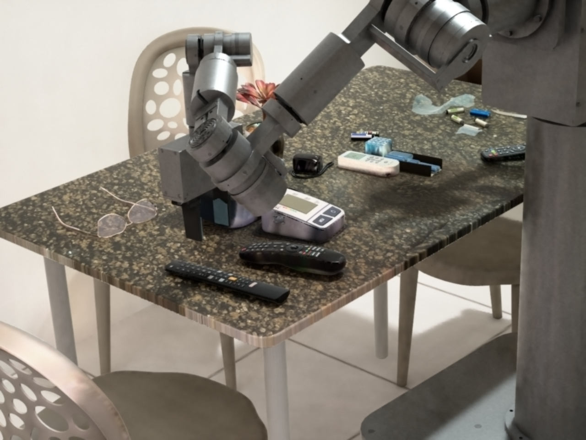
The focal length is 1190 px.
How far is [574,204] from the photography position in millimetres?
1904

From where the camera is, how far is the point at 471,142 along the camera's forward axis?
248.0cm

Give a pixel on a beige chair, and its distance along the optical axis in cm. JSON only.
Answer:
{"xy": [174, 41], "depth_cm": 319.6}

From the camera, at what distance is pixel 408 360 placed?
304.8cm

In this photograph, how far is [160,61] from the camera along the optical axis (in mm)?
3219

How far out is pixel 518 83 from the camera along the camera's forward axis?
5.950 ft

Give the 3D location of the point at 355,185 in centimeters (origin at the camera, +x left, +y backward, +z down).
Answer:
(-12.1, -228.7, -6.6)

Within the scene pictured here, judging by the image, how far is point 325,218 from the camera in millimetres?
2072

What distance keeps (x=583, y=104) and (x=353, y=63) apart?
0.392 m

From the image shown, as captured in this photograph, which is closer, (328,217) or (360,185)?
(328,217)

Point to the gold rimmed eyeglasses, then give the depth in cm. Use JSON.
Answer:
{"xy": [105, 229], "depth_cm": 211.3}

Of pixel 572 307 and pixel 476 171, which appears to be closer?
pixel 572 307

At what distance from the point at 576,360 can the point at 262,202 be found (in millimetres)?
718

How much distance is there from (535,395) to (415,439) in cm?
23.4

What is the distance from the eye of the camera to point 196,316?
6.042 feet

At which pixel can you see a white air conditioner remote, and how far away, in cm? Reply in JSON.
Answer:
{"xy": [382, 169], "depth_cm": 231.7}

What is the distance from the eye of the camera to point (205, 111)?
1624mm

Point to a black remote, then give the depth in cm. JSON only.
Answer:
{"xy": [321, 264], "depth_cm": 192.2}

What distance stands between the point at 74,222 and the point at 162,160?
45.2 centimetres

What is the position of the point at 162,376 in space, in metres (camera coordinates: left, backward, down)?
(0.253, -2.309, 0.305)

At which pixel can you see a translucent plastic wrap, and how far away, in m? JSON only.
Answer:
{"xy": [422, 107], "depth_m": 2.679}

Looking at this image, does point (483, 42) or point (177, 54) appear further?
point (177, 54)

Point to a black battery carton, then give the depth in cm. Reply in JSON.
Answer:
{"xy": [416, 169], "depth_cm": 232.6}
